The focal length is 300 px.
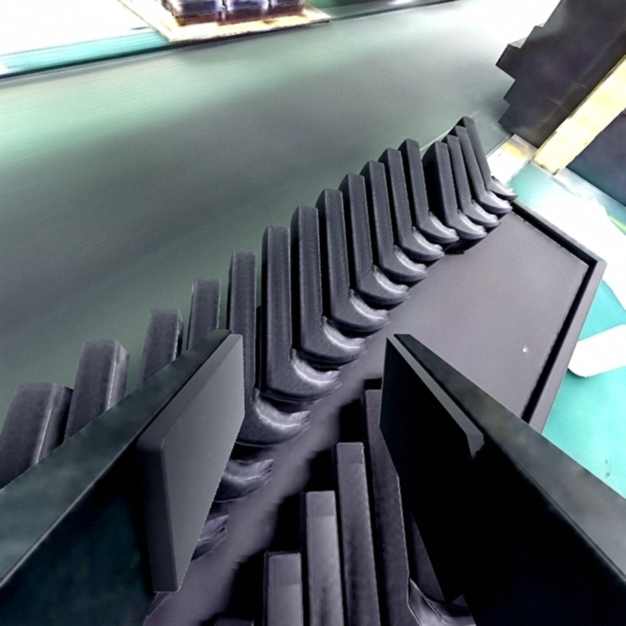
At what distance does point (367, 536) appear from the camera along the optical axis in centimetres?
11.3

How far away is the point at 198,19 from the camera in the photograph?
0.513 m

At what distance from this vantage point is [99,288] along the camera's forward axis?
276 millimetres

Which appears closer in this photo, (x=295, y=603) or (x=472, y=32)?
(x=295, y=603)

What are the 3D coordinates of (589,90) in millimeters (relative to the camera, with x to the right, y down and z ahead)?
(474, -382, 508)

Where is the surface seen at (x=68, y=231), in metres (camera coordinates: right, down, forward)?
(-0.245, -0.081, 0.297)

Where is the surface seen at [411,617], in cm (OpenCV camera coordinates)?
(3.5, 10.8, 10.5)

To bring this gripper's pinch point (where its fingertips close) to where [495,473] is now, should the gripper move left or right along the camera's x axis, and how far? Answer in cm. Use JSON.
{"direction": "right", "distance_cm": 2.1}

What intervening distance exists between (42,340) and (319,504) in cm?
26.5

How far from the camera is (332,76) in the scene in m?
0.573

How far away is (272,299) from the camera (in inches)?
5.88

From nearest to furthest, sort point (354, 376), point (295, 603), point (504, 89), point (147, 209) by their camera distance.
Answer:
point (295, 603) → point (354, 376) → point (147, 209) → point (504, 89)

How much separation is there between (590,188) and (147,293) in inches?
30.51

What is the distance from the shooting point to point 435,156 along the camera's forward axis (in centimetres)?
24.7

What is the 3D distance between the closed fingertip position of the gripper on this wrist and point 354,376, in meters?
0.100

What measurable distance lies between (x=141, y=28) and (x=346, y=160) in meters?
0.423

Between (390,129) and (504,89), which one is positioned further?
(504,89)

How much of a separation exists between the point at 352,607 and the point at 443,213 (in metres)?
0.229

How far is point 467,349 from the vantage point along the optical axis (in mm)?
197

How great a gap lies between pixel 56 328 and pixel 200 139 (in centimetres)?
29.9

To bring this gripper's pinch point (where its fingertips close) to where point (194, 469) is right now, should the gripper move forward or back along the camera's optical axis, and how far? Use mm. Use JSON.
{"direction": "back", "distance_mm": 33}

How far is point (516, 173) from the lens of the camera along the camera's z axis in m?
0.534

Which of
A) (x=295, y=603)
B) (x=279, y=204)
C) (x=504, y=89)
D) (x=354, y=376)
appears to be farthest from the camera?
(x=504, y=89)

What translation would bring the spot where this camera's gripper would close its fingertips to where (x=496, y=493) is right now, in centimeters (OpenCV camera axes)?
(2.1, 0.4, -4.3)

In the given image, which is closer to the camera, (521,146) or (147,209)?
(147,209)

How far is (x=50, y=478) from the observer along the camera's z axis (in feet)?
0.088
